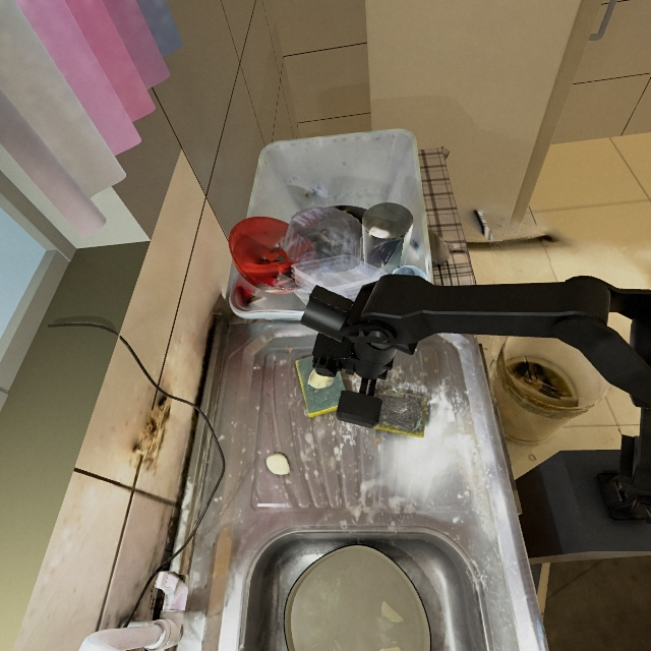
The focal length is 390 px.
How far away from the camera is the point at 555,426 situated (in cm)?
121.3

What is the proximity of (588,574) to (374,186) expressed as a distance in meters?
1.278

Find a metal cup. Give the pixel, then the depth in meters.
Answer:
(390, 220), 0.791 meters

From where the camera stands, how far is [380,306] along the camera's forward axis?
16.69 inches

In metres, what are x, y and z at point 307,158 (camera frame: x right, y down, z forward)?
(-0.047, -0.444, 1.046)

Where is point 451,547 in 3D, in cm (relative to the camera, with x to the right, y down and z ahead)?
(19.4, 34.3, 60.8)

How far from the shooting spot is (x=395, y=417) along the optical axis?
0.693m

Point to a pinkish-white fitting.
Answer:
(180, 584)

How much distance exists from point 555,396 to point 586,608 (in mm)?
597

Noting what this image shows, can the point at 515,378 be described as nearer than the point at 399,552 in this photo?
No

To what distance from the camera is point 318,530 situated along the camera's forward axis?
0.624 metres

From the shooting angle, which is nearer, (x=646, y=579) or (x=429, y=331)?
(x=429, y=331)

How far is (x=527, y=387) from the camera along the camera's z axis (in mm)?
1331

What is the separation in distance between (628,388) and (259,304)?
0.660 metres

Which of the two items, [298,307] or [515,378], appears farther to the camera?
[515,378]

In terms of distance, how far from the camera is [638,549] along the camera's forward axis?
0.550 m

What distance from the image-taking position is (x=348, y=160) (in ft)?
3.411

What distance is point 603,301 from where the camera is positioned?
318mm

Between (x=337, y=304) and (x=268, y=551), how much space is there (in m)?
0.439
